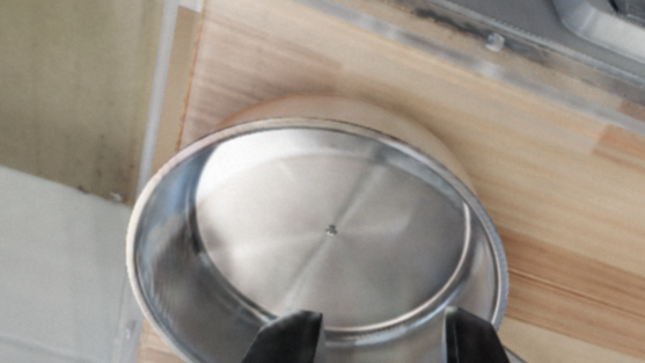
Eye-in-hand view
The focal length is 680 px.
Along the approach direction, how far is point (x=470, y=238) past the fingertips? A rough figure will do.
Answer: It's 5 cm.
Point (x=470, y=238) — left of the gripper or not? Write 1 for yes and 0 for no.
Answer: 0
